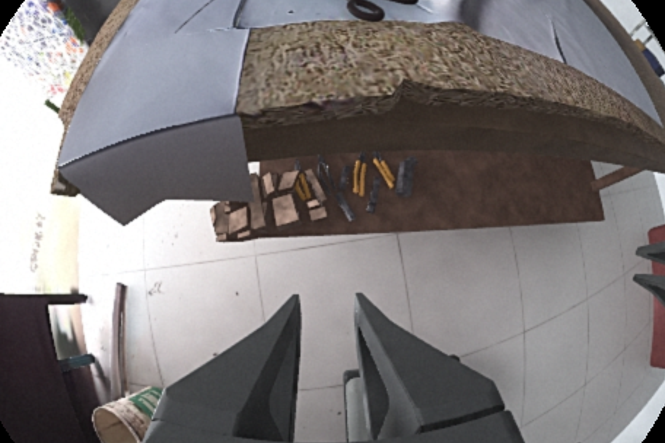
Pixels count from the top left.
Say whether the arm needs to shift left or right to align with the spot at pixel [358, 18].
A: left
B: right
B
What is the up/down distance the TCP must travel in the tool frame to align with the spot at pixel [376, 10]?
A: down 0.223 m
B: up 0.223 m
B
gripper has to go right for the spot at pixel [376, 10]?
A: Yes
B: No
A
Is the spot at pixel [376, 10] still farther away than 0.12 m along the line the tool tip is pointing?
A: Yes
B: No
A
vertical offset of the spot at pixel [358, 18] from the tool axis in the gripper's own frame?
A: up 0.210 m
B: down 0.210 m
A
